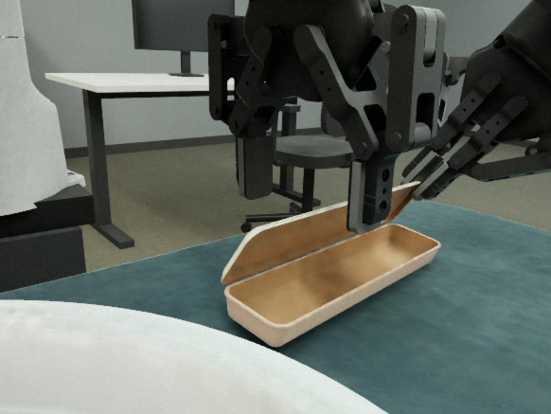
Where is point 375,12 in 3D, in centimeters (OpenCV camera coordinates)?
(4.6, -8.9, 22.9)

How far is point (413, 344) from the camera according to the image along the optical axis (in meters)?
0.292

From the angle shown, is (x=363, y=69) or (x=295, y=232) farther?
(x=295, y=232)

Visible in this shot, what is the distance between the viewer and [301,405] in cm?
10.5

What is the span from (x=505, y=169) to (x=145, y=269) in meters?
0.278

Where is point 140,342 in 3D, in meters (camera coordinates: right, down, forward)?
(-0.035, 0.035, 0.129)

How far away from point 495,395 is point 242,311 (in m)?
0.142

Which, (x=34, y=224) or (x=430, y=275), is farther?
(x=34, y=224)

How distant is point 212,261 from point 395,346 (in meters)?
0.168

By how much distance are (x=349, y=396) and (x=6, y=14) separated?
43.2 centimetres

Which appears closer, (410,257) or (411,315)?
(411,315)

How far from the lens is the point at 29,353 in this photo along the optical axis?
0.135 m

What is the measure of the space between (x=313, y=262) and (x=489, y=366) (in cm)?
13.4

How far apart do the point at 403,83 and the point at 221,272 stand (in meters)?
0.221

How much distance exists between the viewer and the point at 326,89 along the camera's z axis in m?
0.232

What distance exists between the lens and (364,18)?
0.218 metres

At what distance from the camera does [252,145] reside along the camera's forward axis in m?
0.295

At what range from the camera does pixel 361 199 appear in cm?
24.0

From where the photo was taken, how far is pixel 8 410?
5.39 inches

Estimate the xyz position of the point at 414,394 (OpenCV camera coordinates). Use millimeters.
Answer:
(71, 96, 248)

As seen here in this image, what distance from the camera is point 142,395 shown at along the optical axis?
12.8 centimetres

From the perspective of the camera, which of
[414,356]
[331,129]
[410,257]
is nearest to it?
[414,356]

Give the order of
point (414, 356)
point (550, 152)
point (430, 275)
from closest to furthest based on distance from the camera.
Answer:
point (414, 356) < point (550, 152) < point (430, 275)
